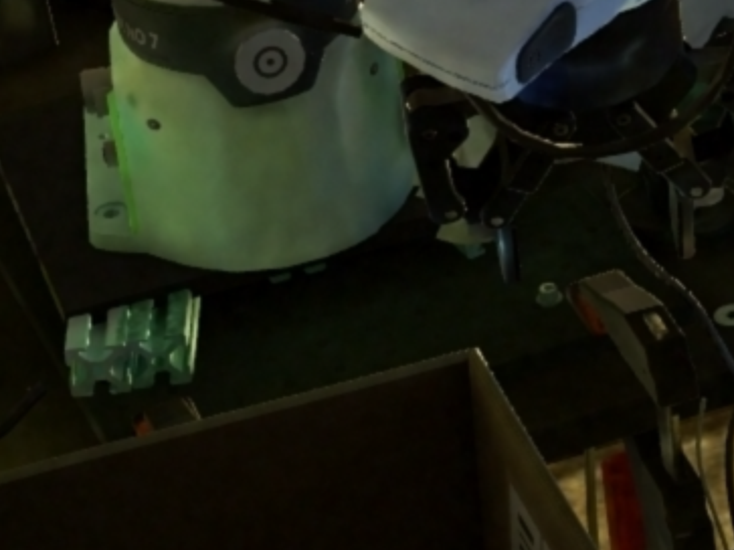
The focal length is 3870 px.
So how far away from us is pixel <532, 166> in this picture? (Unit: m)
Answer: about 1.47 meters
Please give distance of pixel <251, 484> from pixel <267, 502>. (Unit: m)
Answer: about 0.01 meters
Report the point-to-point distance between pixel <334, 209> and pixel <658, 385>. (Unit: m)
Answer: about 0.20 meters
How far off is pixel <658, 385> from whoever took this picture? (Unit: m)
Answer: about 1.80 meters
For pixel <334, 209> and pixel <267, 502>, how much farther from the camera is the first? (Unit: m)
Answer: about 0.33 meters
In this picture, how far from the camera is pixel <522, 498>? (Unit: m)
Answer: about 1.52 meters
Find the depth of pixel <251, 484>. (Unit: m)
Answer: about 1.56 meters
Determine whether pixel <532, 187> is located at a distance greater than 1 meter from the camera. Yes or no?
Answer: yes
